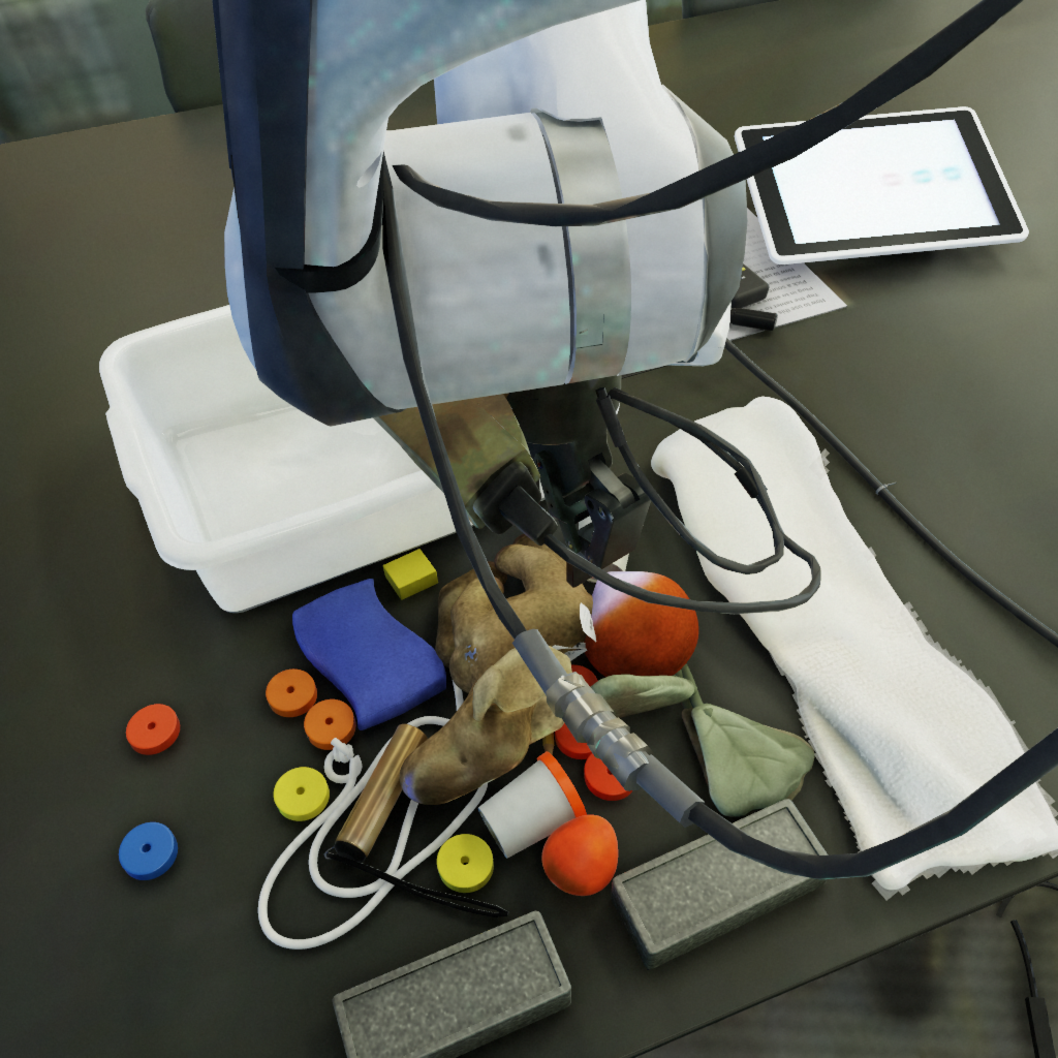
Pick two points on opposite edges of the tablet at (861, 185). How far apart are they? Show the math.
Physical size: about 26.5 cm
Opposite edges: (752, 196), (1003, 173)
Apparent size = sqrt((1003 - 752)^2 + (196 - 173)^2) = 252 px
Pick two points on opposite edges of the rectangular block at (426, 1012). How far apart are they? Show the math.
Physical size: about 12.5 cm
Opposite edges: (344, 1047), (558, 957)
Apparent size = sqrt((558 - 344)^2 + (1047 - 957)^2) = 232 px
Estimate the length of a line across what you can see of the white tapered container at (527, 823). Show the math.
Physical size: about 3.9 cm
Opposite edges: (507, 784), (543, 837)
Apparent size = sqrt((543 - 507)^2 + (837 - 784)^2) = 64 px
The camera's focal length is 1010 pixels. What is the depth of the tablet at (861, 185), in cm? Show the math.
Depth = focal length * physical size / apparent size = 1010 * 26.5 / 252 = 106.2 cm
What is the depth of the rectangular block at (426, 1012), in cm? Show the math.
Depth = focal length * physical size / apparent size = 1010 * 12.5 / 232 = 54.4 cm
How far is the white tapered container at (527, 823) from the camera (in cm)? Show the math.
Depth = focal length * physical size / apparent size = 1010 * 3.9 / 64 = 61.5 cm
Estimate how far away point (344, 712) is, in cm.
70.2
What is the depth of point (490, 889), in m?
0.63
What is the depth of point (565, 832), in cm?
61.1
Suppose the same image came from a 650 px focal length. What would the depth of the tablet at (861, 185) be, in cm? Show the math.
Depth = focal length * physical size / apparent size = 650 * 26.5 / 252 = 68.4 cm
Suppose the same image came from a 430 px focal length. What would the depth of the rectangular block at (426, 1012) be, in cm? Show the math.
Depth = focal length * physical size / apparent size = 430 * 12.5 / 232 = 23.2 cm
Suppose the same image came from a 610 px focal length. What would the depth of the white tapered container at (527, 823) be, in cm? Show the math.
Depth = focal length * physical size / apparent size = 610 * 3.9 / 64 = 37.2 cm
